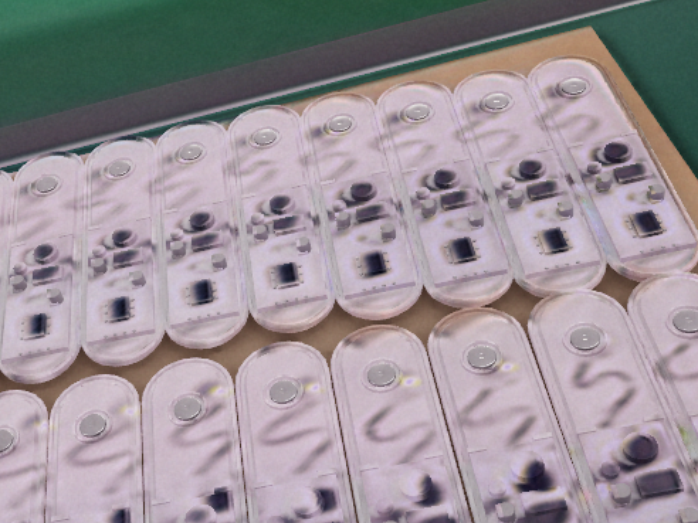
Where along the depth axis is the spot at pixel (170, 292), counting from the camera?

18.3 in

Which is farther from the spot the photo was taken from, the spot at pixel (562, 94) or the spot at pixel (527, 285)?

The spot at pixel (562, 94)

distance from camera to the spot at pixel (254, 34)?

25.4 in

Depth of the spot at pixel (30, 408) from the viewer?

17.1 in

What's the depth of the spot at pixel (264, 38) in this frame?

25.2 in

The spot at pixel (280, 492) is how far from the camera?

15.4 in

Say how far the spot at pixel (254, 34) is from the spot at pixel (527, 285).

10.7 in

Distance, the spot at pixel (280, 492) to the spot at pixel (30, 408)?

4.4 in

